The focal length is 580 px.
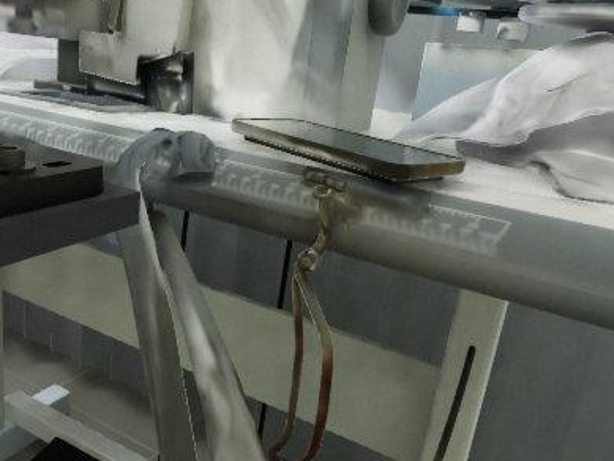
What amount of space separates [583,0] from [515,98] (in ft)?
0.275

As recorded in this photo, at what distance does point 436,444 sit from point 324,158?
1.254ft

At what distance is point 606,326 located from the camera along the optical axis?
0.939ft

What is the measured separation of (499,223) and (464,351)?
29.7 centimetres

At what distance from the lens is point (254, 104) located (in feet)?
1.662

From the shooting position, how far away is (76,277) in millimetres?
905

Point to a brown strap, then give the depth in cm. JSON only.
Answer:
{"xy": [318, 434], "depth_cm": 33.2}

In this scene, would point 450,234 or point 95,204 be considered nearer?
point 95,204

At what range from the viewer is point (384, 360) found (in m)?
0.715

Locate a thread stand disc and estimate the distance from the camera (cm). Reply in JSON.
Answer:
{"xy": [509, 7], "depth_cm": 69.2}

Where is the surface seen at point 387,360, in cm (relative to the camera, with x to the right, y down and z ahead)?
(9.3, 15.5, 71.3)

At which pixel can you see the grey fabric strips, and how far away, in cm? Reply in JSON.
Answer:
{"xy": [153, 341], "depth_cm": 37.7}

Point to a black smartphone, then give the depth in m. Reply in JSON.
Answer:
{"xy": [311, 142], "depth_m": 0.362}

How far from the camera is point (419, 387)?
27.73 inches

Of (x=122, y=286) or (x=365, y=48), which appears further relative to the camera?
(x=122, y=286)

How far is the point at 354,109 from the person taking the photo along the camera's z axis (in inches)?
20.86

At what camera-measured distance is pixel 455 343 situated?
58.0 cm

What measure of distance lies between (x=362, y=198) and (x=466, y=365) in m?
0.294

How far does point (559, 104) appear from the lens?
0.423 meters

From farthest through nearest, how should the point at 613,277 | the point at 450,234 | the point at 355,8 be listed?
the point at 355,8 > the point at 450,234 > the point at 613,277

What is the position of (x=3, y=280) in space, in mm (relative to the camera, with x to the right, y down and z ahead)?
(-541, 89, 985)
